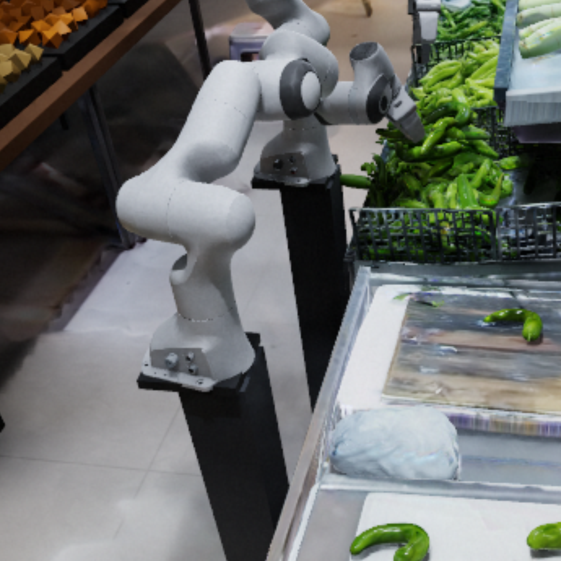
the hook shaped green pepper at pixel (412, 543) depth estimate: 1.25 metres
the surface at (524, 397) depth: 1.61 metres
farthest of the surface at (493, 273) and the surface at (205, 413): the surface at (493, 273)
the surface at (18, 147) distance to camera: 2.97 metres
